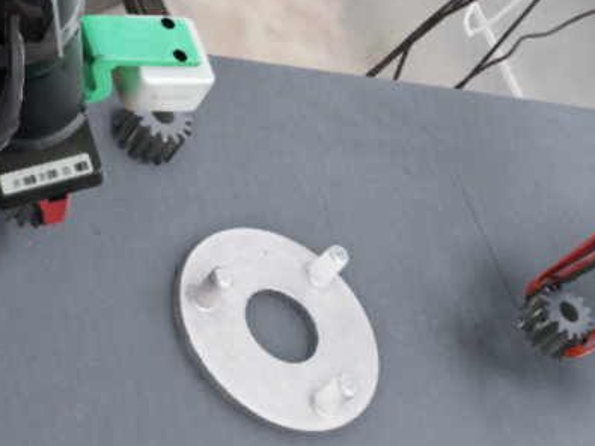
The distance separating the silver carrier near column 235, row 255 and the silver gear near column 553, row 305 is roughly 20.8 centimeters.
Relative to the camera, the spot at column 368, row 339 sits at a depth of 85.6 centimeters.
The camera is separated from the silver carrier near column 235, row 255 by 83.5 centimeters.
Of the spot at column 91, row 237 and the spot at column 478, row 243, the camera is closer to the spot at column 91, row 237.
